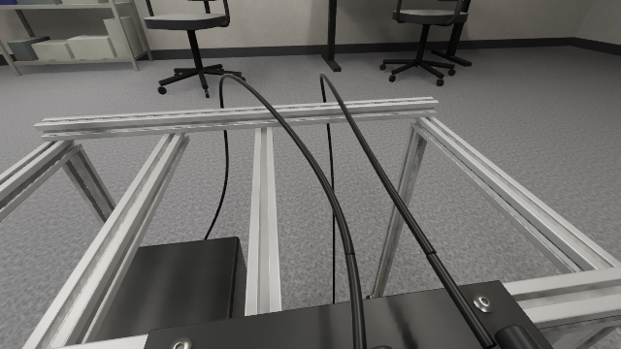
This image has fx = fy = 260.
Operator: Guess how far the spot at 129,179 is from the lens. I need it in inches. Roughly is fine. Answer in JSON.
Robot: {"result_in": 43}
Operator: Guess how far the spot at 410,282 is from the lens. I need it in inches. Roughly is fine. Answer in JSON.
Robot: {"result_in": 28}
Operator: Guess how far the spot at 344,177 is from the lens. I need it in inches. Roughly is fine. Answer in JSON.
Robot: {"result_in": 44}
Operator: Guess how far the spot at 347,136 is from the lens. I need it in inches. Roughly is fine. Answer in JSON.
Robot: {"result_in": 56}
